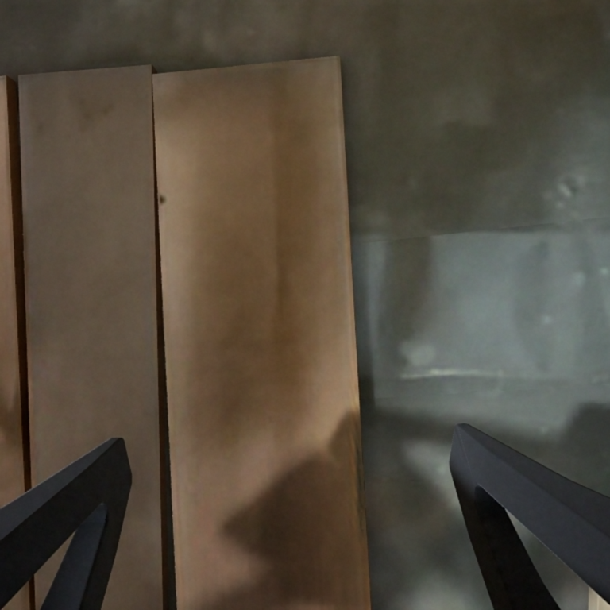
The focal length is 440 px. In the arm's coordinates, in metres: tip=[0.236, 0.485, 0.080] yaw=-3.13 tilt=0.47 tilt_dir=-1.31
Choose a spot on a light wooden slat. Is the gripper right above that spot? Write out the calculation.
Light wooden slat: pixel (247, 266)
Spot straight below the gripper: (306, 411)
Error right in the image: about -0.020 m
Error up in the image: about 0.052 m
Image right, in the arm's axes = (cos(yaw), sin(yaw)) = (cos(-3.13), sin(-3.13)) = (-1.000, -0.012)
Image up, in the arm's axes = (-sin(yaw), cos(yaw)) = (0.012, -1.000)
Move = error right * image right + error up * image up = -0.020 * (-1.000, -0.012) + 0.052 * (0.012, -1.000) = (0.021, -0.052) m
New position = tip + move = (0.236, 0.485) + (0.021, -0.052) = (0.257, 0.433) m
Distance to move = sqrt(0.021^2 + (-0.052)^2) = 0.056 m
Lined up (within 0.02 m)? 0.056 >= 0.02, so no
